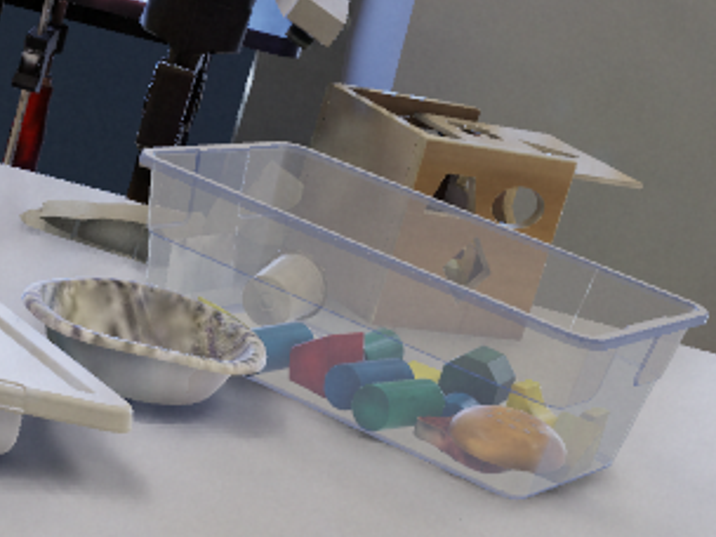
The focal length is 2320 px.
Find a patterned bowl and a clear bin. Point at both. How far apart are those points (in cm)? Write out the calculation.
Patterned bowl: pixel (123, 333), depth ≈ 143.7 cm
Clear bin: pixel (462, 366), depth ≈ 135.7 cm
Gap across the image ≈ 20.4 cm
Depth gap = 143.7 − 135.7 = 8.0 cm
Straight-line distance = √(gap across the image² + depth gap²) = √(20.4² + 8.0²) = 21.9 cm
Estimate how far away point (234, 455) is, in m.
1.309
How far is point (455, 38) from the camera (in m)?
2.870
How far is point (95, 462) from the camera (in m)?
1.237
